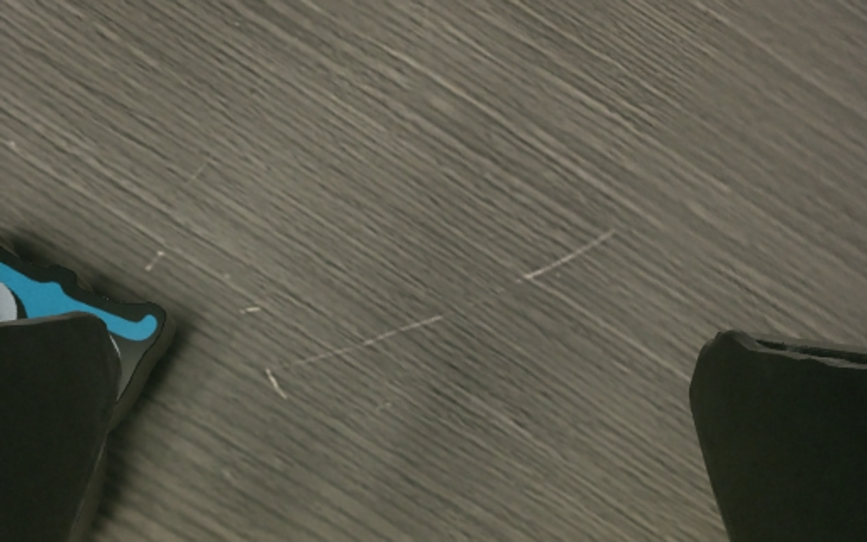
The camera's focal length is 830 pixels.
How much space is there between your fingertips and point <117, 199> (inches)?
4.8
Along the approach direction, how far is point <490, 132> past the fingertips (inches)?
4.5
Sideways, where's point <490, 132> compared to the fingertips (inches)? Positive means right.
+0.7
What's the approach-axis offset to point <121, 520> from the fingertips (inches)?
1.1
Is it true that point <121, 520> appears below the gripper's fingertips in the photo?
yes
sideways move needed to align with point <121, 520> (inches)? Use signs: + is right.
-2.6
